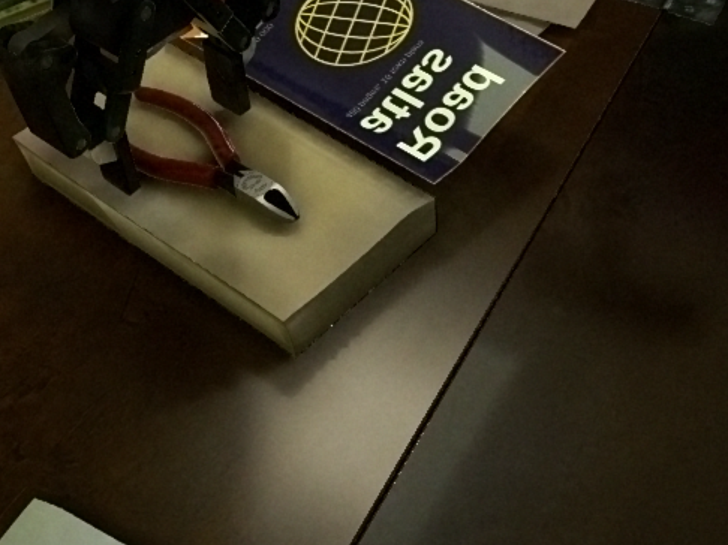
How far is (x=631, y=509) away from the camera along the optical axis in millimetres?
523

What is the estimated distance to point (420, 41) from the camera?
65.7 centimetres

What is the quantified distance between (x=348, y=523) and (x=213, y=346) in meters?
0.115

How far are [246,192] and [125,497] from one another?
15.2 cm

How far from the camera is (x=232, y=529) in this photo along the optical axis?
0.525 metres

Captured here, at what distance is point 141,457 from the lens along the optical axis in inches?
21.69

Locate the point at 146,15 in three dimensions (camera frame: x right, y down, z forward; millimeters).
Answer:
(-92, -109, 546)

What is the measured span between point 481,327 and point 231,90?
17.1cm

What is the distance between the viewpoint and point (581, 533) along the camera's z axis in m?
0.517

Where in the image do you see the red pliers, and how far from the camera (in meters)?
(253,186), 0.599 meters

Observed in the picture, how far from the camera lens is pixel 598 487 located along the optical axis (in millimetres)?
531

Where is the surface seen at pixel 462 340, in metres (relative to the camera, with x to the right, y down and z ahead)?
(0.045, 0.032, 0.583)

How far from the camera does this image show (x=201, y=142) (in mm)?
638

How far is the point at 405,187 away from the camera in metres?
0.613
